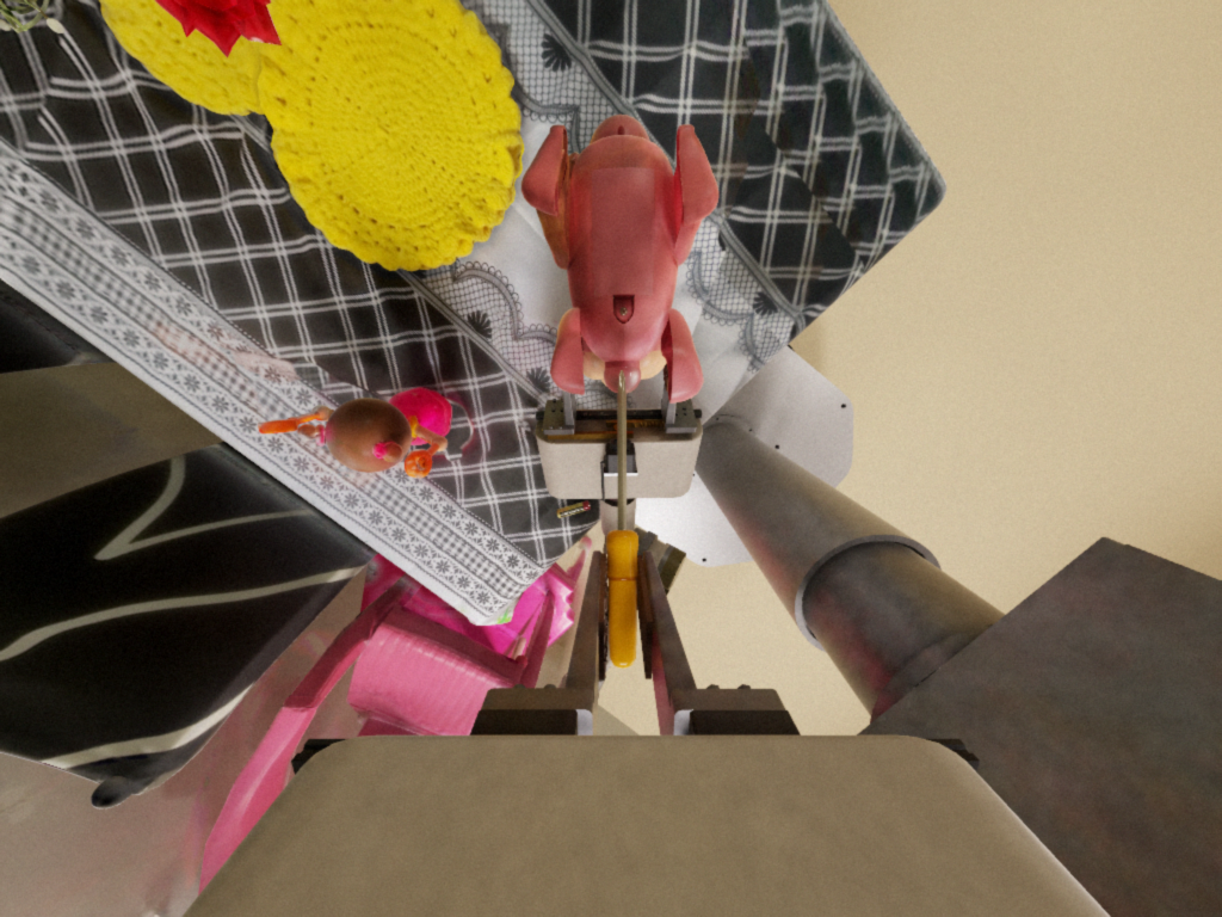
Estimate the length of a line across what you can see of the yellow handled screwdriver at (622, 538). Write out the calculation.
True span ≈ 13.8 cm
Endpoints: (622, 370), (622, 668)
Span in the image = 668 − 370 = 298 px
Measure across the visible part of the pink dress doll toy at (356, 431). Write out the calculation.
True span ≈ 7.2 cm
Endpoints: (351, 400), (364, 471)
Span in the image = √((364 − 351)² + (471 − 400)²) = 72 px
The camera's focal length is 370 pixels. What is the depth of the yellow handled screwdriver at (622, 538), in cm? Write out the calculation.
Depth = focal length × true span / span in the image = 370 × 13.8 / 298 = 17.1 cm
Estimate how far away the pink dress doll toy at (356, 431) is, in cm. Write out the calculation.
Depth = focal length × true span / span in the image = 370 × 7.2 / 72 = 37.0 cm
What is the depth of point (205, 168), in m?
0.433
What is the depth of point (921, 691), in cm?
24.8
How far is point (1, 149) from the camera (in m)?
0.427
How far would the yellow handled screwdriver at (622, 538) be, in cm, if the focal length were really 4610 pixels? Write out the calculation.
Depth = focal length × true span / span in the image = 4610 × 13.8 / 298 = 213.5 cm
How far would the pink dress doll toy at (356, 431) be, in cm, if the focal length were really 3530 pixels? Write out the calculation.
Depth = focal length × true span / span in the image = 3530 × 7.2 / 72 = 353.0 cm
